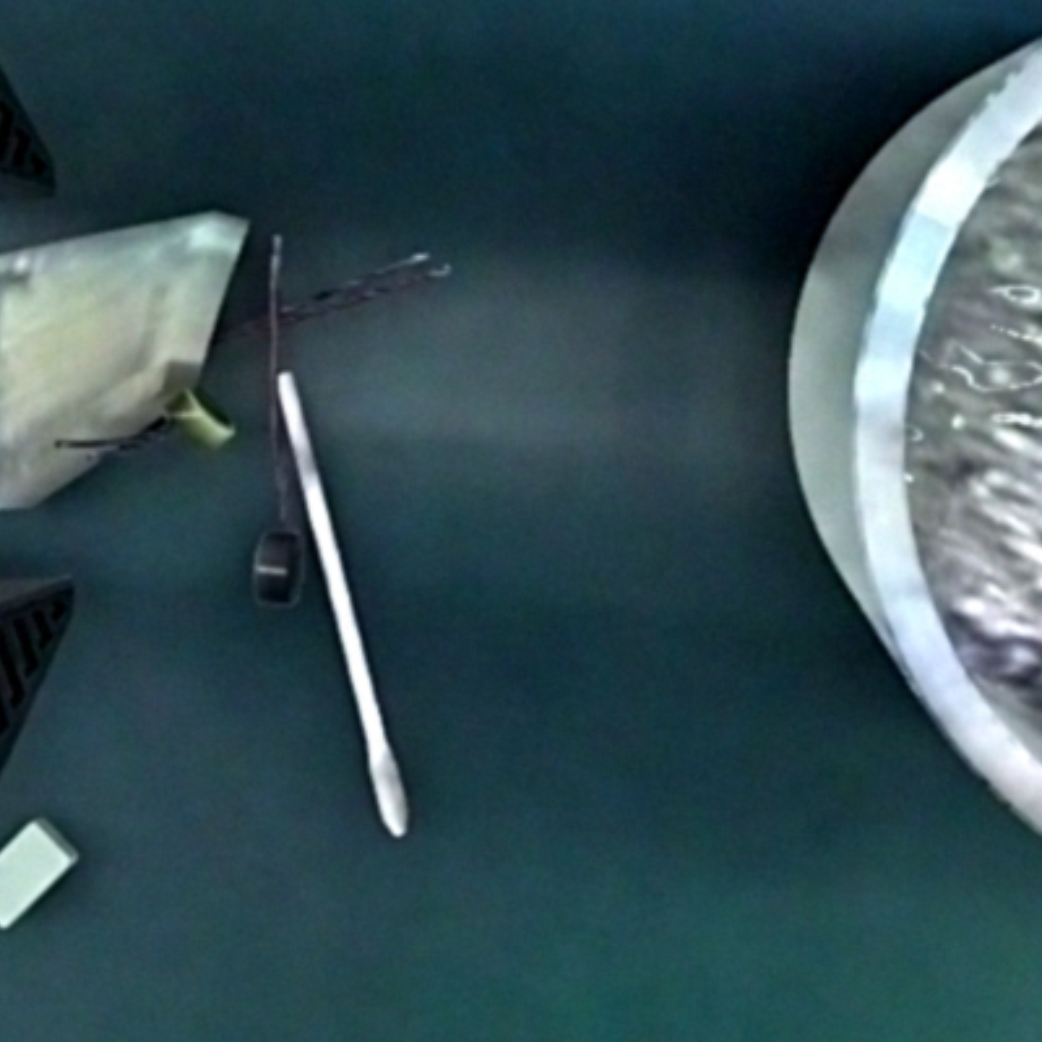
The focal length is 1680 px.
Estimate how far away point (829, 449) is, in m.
0.17
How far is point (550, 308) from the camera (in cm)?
22.0
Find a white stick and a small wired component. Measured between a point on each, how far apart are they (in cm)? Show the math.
White stick: at (358, 668), depth ≈ 21.7 cm
Small wired component: at (209, 433), depth ≈ 21.3 cm
Difference across the image ≈ 3.5 cm
Depth difference = 21.7 - 21.3 = 0.4 cm
Total distance = √(difference across the image² + depth difference²) = √(3.5² + 0.4²) = 3.5 cm
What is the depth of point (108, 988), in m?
0.22
